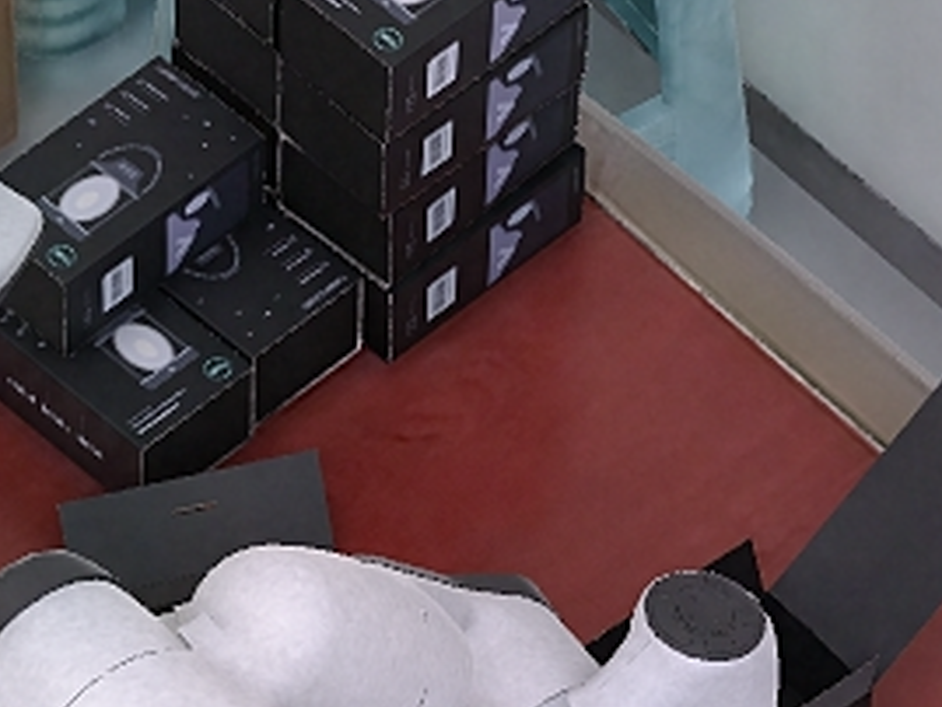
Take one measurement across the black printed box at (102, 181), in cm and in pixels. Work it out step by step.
Real size: about 12.2 cm
Endpoints: (61, 126), (173, 276)
Apparent size = sqrt((173 - 61)^2 + (276 - 126)^2) = 187 px
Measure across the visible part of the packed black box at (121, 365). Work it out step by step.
Real size: about 12.3 cm
Endpoints: (54, 447), (175, 301)
Apparent size = sqrt((175 - 54)^2 + (447 - 301)^2) = 190 px
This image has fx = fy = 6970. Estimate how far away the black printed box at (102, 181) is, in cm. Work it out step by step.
Depth = focal length * real size / apparent size = 6970 * 12.2 / 187 = 454.7 cm
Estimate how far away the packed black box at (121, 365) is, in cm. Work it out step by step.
Depth = focal length * real size / apparent size = 6970 * 12.3 / 190 = 451.2 cm
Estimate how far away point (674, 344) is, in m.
4.589
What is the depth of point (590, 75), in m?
5.798
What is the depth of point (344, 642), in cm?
362.0
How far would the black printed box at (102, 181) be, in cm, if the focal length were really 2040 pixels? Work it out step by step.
Depth = focal length * real size / apparent size = 2040 * 12.2 / 187 = 133.1 cm
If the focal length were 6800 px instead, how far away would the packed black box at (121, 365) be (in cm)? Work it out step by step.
Depth = focal length * real size / apparent size = 6800 * 12.3 / 190 = 440.2 cm
